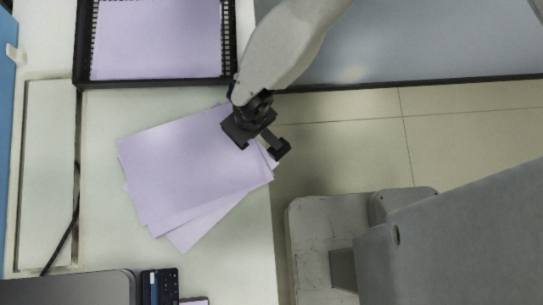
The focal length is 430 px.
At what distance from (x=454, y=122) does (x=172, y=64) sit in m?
1.312

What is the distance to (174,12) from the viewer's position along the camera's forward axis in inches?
42.30

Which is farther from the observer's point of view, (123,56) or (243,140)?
(123,56)

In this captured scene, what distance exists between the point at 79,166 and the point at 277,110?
3.105ft

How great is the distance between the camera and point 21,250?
3.025 ft

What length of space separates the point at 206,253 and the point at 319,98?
1077 mm

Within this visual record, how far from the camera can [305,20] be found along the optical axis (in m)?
0.665

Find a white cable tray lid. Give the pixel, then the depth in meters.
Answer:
(53, 130), 0.991 meters

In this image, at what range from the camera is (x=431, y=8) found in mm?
1299

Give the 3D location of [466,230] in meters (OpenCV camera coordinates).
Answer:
(0.162, 0.065, 0.357)

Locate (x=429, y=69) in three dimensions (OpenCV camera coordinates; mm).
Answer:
(646, -338, 1749)

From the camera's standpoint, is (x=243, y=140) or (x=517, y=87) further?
(x=517, y=87)

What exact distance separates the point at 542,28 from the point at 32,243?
167.6cm

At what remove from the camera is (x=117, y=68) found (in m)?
1.030

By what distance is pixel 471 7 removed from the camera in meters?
1.312

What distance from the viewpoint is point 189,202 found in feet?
3.145

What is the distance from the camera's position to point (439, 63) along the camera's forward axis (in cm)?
169.9

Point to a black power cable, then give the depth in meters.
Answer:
(49, 263), 0.903 meters

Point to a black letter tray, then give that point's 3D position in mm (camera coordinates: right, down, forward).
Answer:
(83,43), at (-452, -262, 1030)

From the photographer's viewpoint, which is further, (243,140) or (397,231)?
(243,140)
